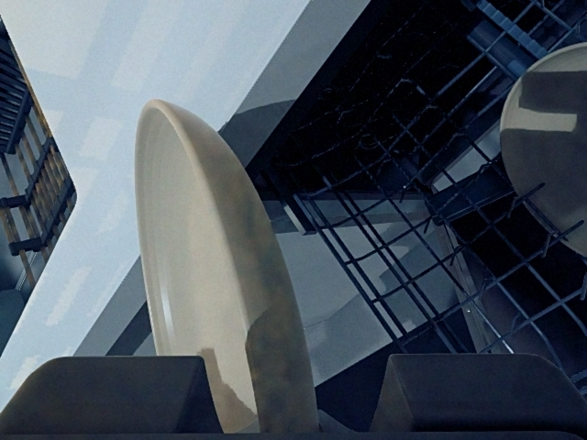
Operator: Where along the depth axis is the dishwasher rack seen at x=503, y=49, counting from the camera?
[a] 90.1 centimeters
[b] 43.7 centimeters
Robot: b
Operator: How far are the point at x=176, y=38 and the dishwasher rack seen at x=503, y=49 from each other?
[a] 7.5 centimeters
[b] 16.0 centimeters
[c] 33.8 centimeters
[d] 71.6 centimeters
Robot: c
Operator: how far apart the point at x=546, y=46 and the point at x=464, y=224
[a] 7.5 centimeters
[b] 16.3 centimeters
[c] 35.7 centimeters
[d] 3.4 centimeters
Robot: c
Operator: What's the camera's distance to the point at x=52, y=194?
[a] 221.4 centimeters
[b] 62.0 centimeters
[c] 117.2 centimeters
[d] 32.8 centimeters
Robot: b
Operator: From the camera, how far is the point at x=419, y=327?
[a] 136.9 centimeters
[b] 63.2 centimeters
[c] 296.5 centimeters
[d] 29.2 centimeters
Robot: b
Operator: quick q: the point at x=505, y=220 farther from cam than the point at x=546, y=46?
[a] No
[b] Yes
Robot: a
